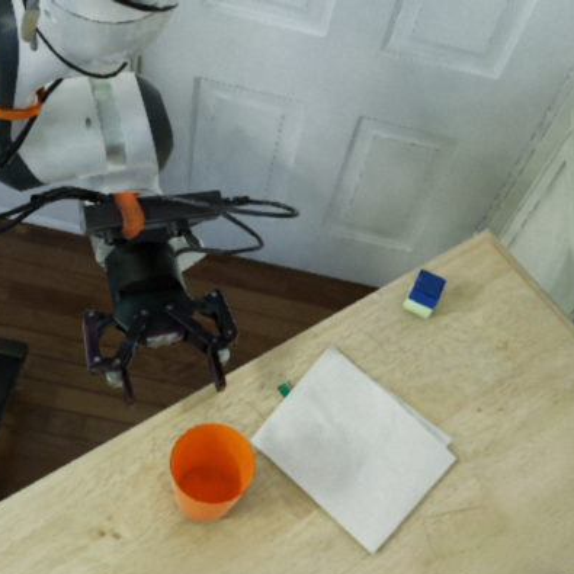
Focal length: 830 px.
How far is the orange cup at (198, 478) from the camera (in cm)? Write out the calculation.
True size: about 8.5 cm
Opposite edges: (177, 503), (239, 434)
Size in pixels = sqrt((239 - 177)^2 + (503 - 434)^2) = 93 px
Depth = focal length * true size / size in pixels = 830 * 8.5 / 93 = 75.9 cm
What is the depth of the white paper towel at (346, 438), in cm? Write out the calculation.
True size: about 18.6 cm
Opposite edges: (282, 383), (418, 501)
Size in pixels = sqrt((418 - 282)^2 + (501 - 383)^2) = 180 px
Depth = focal length * true size / size in pixels = 830 * 18.6 / 180 = 85.8 cm
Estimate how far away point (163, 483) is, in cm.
80.5
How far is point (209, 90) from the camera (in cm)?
163.0
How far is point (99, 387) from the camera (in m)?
1.830
